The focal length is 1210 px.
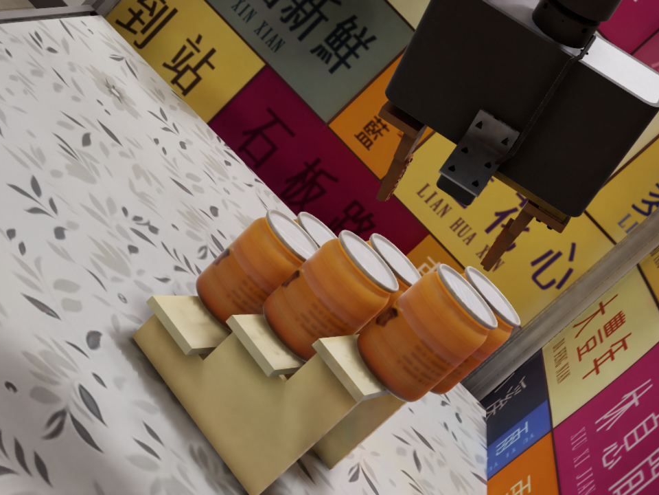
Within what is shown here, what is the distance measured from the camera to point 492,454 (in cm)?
140.1

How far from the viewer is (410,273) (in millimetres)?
978

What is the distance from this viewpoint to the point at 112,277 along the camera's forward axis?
3.206 ft

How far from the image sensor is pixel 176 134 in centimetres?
138.6

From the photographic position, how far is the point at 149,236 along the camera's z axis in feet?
3.604

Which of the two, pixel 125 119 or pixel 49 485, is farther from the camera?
pixel 125 119

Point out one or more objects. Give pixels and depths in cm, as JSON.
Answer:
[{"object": "orange cylindrical container", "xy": [400, 335], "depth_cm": 85.9}, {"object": "light wooden tiered shelf", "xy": [268, 427], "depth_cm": 87.7}]

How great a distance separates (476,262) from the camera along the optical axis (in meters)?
1.610

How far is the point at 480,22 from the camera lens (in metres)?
0.677

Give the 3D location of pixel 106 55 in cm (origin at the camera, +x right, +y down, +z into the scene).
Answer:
(-25.7, -22.2, 139.9)

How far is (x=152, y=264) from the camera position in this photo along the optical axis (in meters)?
1.058

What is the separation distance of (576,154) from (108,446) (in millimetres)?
353

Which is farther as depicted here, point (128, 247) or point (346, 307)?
point (128, 247)

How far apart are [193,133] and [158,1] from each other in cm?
24.6

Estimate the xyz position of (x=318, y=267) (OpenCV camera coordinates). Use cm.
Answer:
(-0.8, 1.4, 88.9)

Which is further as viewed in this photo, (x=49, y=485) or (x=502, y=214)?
(x=502, y=214)

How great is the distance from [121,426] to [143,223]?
328 millimetres

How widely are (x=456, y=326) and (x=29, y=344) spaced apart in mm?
292
